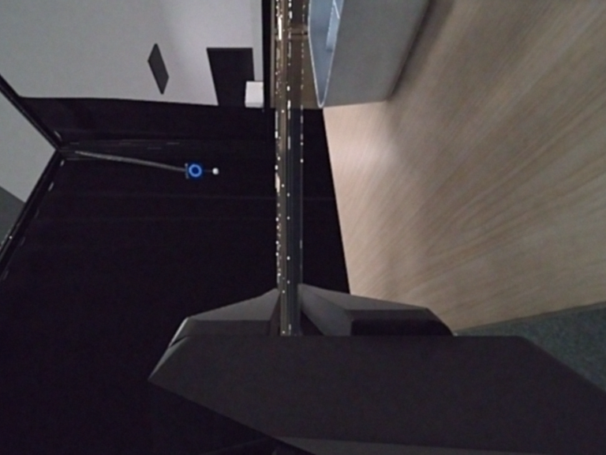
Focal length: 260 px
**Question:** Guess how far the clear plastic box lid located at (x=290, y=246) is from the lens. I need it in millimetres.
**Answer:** 107 millimetres

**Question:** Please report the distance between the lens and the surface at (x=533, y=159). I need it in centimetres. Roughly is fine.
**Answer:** 15 centimetres

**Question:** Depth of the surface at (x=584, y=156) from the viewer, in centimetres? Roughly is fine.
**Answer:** 13 centimetres

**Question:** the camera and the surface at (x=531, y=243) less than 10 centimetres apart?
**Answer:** no

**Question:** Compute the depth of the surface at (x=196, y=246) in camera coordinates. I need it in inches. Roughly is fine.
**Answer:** 53 inches

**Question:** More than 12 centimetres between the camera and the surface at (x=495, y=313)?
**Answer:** yes

